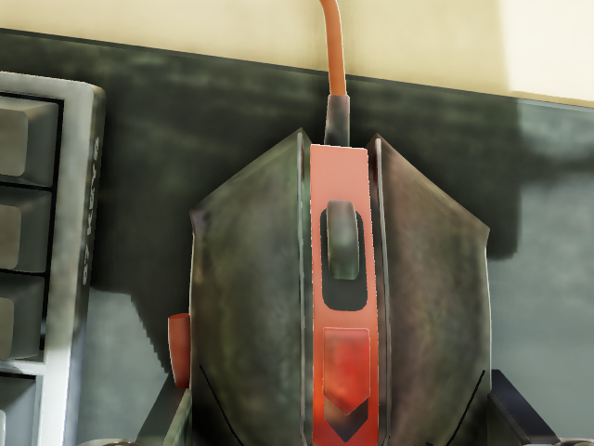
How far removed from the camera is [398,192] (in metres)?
0.132

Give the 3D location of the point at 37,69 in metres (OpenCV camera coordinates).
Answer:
(-0.062, -0.037, 0.155)

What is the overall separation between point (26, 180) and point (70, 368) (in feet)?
0.143

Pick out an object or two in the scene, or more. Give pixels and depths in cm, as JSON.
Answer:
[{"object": "orange-red mouse cable", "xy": [334, 43], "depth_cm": 13.8}, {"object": "black computer mouse", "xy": [316, 281], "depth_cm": 12.3}]

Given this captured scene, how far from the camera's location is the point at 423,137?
157 mm

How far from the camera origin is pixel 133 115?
156 millimetres

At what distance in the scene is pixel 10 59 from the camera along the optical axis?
0.508 ft

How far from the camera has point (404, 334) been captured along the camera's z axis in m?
0.123

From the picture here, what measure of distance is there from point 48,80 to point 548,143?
116 millimetres

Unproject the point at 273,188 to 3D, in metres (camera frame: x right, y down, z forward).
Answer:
(-0.005, -0.007, 0.132)

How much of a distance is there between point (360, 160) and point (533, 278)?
0.061 m

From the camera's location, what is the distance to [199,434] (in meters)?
0.130

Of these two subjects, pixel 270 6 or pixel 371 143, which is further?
pixel 270 6

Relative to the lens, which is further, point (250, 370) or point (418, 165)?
point (418, 165)

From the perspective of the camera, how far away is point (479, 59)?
157 mm

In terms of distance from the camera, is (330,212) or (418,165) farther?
(418,165)

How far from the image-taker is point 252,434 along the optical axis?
0.404 ft

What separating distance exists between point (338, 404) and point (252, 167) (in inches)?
2.00
